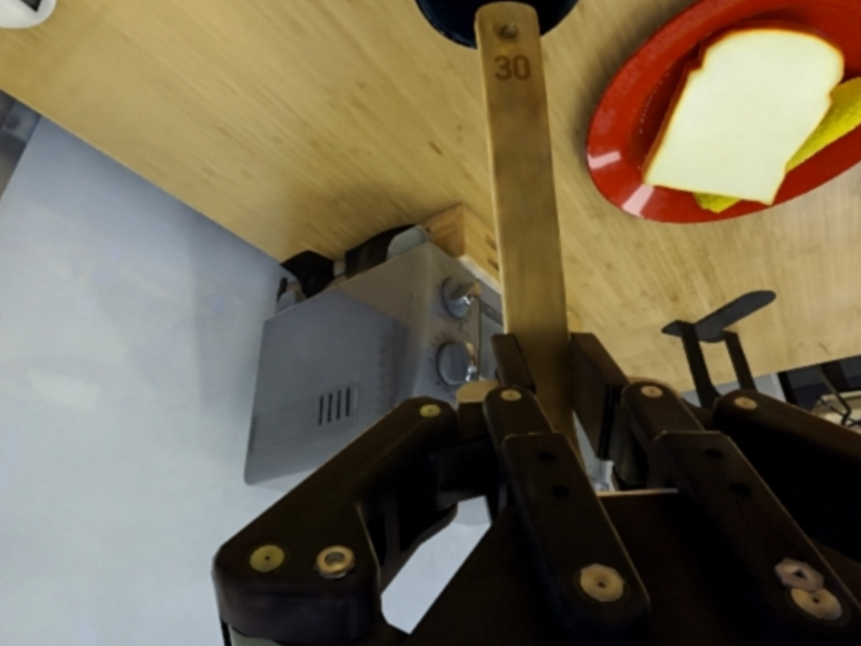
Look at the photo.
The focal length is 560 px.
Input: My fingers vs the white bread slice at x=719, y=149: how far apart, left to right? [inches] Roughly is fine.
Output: In the left-right direction, the white bread slice at x=719, y=149 is displaced from the claw by 8 inches to the right.
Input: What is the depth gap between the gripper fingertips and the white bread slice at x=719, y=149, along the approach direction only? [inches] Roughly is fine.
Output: Along where the gripper points, the separation between its tips and the white bread slice at x=719, y=149 is 12 inches.
